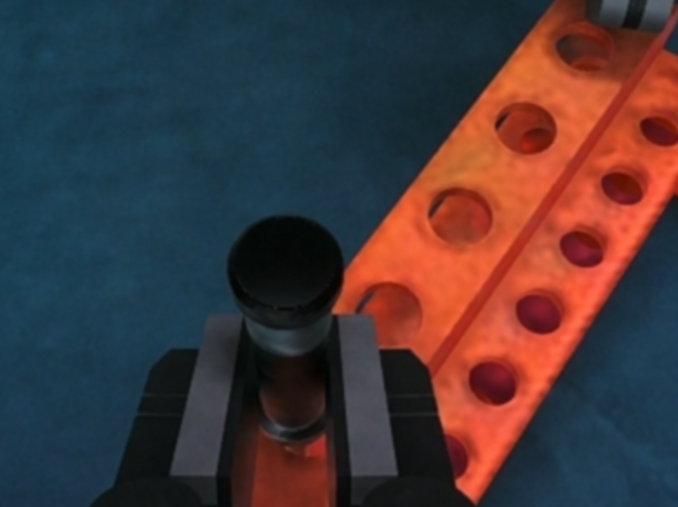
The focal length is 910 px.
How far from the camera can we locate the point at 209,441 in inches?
4.06

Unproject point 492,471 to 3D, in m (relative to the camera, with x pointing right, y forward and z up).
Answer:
(0.033, 0.196, -0.046)

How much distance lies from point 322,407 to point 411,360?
0.03 meters

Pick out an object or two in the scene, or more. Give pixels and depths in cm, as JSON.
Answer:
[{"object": "small black screwdriver", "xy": [299, 299], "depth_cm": 10.1}]

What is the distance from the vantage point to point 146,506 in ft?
0.30

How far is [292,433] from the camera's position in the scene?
0.15 metres

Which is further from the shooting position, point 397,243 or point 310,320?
point 397,243

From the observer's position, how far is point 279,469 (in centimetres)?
16.3

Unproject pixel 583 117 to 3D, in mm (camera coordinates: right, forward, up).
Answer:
(52, 193, 29)

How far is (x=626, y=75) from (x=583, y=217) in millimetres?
38

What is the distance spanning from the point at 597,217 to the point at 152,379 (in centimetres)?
13.4

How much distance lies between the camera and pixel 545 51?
0.656 feet

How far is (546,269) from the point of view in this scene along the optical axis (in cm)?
21.5

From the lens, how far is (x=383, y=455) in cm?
10.1

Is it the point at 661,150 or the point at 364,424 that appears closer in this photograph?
the point at 364,424

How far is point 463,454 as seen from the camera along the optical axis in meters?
0.22

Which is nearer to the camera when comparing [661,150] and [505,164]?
[505,164]
